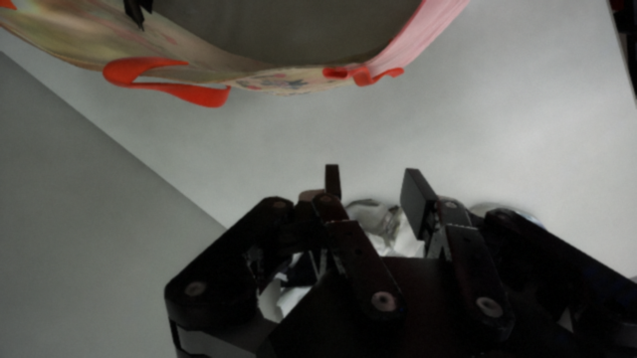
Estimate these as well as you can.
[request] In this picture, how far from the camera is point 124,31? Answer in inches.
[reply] 12.2 inches
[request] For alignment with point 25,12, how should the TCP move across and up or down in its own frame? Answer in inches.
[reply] 11.5 inches left; 3.6 inches up
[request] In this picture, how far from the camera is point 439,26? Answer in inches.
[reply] 7.3 inches
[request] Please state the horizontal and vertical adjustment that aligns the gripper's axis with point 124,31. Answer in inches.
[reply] 8.8 inches left; 3.0 inches up
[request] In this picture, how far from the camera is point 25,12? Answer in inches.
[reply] 10.9 inches
